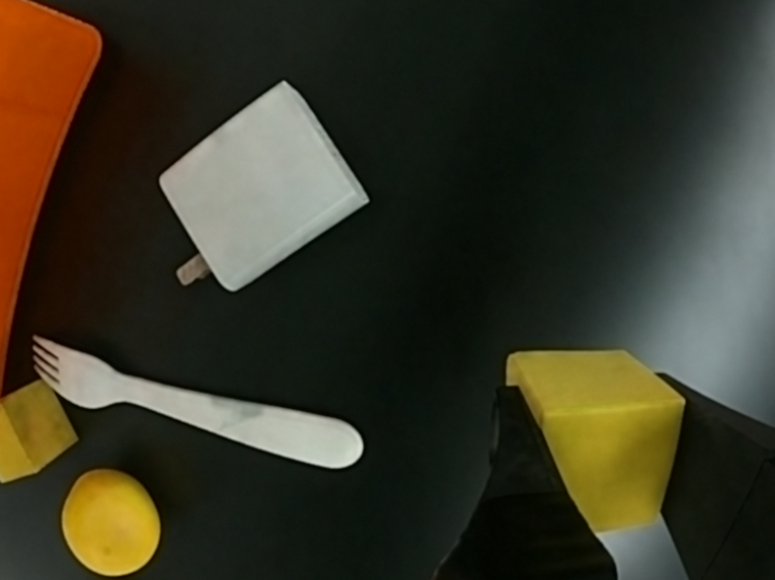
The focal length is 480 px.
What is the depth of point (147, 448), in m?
0.181
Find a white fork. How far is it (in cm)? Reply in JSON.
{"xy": [321, 443], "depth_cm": 17.1}
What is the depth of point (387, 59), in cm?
15.5
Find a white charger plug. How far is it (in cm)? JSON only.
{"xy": [284, 153], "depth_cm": 13.2}
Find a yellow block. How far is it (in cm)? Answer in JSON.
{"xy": [19, 439], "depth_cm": 14.7}
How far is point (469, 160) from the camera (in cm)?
15.9
